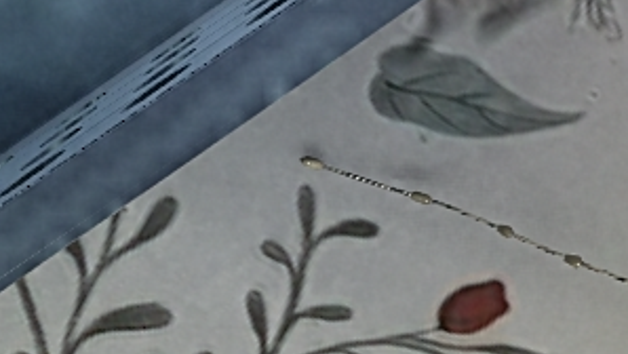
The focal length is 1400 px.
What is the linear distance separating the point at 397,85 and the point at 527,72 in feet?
0.066

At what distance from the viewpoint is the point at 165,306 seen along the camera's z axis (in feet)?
0.706

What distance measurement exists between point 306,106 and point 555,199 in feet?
0.135

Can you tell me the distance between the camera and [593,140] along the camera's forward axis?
0.213m

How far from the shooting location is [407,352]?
0.217 metres

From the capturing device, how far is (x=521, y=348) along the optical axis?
0.714 ft

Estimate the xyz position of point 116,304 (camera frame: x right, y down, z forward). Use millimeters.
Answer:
(-30, 19, 215)

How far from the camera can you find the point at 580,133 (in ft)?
0.700

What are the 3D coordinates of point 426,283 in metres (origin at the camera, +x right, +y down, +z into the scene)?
(0.017, 0.016, 0.216)

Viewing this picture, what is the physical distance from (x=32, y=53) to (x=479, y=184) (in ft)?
0.227

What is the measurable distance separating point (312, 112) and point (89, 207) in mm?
88

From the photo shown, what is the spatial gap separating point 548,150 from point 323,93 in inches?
1.41

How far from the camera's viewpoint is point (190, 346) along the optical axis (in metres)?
0.216

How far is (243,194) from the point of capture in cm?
21.3

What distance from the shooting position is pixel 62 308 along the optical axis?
21.5 centimetres

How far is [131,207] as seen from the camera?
0.699 ft

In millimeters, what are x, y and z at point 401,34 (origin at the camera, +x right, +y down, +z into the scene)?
(13, -21, 211)
